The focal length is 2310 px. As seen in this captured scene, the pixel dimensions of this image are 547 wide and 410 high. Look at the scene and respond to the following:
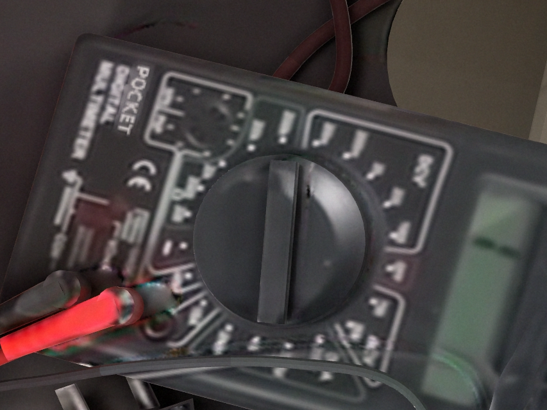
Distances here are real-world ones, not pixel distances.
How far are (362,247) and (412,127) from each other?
29mm

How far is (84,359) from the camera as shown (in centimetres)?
52.2

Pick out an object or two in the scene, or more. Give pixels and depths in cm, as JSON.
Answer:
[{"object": "red cable", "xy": [294, 63], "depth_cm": 54.5}]

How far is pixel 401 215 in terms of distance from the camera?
0.51m

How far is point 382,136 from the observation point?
515 millimetres

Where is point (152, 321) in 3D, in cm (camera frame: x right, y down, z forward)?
(-2.7, 2.6, 52.0)

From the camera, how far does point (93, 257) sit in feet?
1.71

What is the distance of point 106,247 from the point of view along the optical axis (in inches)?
20.53

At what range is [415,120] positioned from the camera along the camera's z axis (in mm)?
514

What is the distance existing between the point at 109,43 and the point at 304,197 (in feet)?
0.19

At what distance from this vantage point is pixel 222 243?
51.5 centimetres

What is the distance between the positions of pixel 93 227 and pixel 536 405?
107 millimetres

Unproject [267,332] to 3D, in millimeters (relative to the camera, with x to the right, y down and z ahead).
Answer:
(-1, 28, 517)

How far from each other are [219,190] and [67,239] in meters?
0.04

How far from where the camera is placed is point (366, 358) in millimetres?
514
